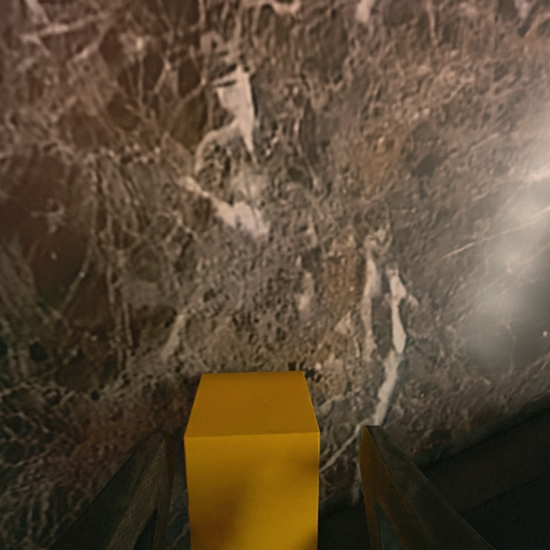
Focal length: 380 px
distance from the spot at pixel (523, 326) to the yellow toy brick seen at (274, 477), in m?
approx. 0.090 metres
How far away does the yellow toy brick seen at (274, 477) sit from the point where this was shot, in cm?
approx. 9.0 centimetres
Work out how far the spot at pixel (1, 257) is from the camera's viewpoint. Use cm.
approx. 10.6 centimetres
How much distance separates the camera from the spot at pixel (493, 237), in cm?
approx. 11.3 centimetres
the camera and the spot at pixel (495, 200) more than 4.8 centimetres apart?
yes
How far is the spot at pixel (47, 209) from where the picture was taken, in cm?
approx. 10.3 centimetres
